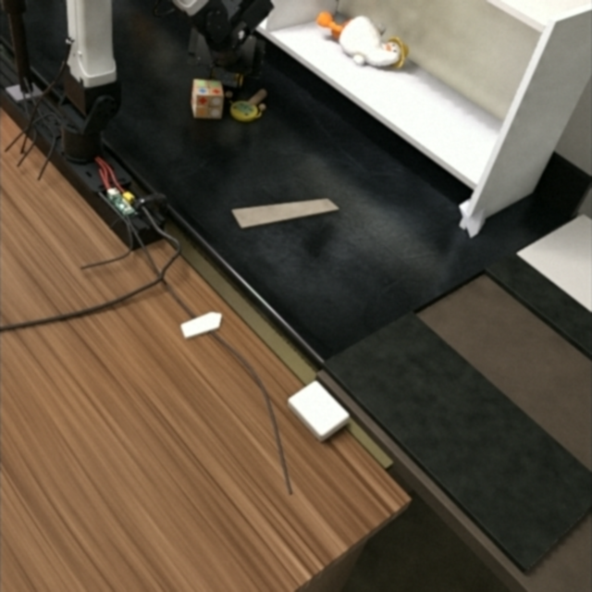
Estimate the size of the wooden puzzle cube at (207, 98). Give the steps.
Physical size ≈ 6.9 cm
Edges: (205, 118), (209, 80)
Size in pixels = sqrt((209 - 205)^2 + (118 - 80)^2) = 38 px
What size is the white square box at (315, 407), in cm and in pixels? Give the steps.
Physical size ≈ 7.1 cm
Edges: (300, 391), (336, 430)
Size in pixels = sqrt((336 - 300)^2 + (430 - 391)^2) = 53 px
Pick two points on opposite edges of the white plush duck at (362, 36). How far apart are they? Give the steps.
Physical size ≈ 7.2 cm
Edges: (348, 53), (374, 24)
Size in pixels = sqrt((374 - 348)^2 + (53 - 24)^2) = 39 px
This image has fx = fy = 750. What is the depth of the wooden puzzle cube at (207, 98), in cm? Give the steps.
Depth = focal length * physical size / size in pixels = 750 * 6.9 / 38 = 136.2 cm
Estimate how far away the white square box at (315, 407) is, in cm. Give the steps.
Depth = focal length * physical size / size in pixels = 750 * 7.1 / 53 = 100.5 cm
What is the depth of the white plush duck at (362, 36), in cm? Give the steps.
Depth = focal length * physical size / size in pixels = 750 * 7.2 / 39 = 138.5 cm
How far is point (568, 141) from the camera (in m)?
2.272
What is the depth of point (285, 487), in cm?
93.3
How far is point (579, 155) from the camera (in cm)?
226.2
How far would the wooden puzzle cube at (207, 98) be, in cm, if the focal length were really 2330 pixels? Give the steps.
Depth = focal length * physical size / size in pixels = 2330 * 6.9 / 38 = 423.1 cm
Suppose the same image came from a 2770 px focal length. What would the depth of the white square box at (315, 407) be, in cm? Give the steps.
Depth = focal length * physical size / size in pixels = 2770 * 7.1 / 53 = 371.1 cm
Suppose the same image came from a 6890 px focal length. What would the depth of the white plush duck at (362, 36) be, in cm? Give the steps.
Depth = focal length * physical size / size in pixels = 6890 * 7.2 / 39 = 1272.0 cm
